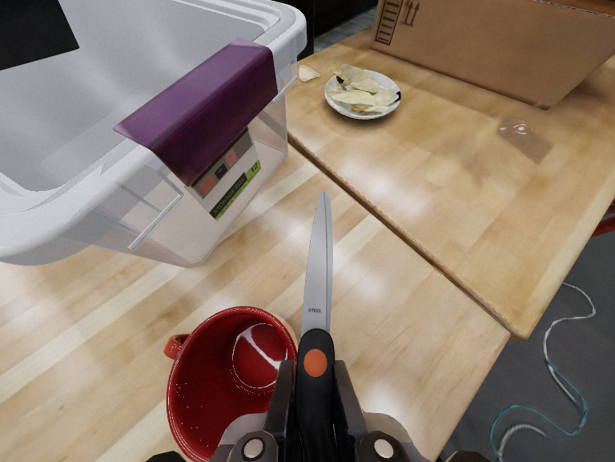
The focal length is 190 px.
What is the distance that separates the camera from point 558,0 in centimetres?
26.6

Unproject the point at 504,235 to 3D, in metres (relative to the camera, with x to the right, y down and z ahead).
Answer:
(0.267, 0.006, 0.252)

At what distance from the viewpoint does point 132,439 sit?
17.3cm

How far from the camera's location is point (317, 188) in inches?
11.18

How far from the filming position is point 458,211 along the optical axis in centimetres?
26.7

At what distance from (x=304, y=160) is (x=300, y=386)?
29.0cm

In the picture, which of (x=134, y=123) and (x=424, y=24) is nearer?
(x=134, y=123)

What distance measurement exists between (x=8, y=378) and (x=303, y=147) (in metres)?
0.44

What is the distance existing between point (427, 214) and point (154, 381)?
380 mm

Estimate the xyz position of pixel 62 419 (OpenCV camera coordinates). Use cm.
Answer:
(-23.6, 18.1, 17.8)

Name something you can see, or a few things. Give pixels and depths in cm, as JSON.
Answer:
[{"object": "clear wrapper", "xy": [519, 135], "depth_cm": 31.9}, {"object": "scissors", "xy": [309, 440], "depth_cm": 7.3}, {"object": "potato chip", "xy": [384, 97], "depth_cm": 33.9}, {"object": "plastic storage box", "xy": [245, 139], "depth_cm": 19.4}, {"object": "white plate", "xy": [381, 78], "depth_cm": 35.9}]

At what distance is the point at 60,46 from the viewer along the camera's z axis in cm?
14.8

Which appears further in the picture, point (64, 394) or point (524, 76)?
point (524, 76)

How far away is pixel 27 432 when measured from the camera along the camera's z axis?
6.88 inches

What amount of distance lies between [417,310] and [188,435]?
228 mm

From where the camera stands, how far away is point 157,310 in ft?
0.71

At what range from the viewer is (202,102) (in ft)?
0.37

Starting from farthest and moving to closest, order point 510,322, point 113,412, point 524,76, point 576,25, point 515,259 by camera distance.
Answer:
1. point 524,76
2. point 576,25
3. point 515,259
4. point 510,322
5. point 113,412
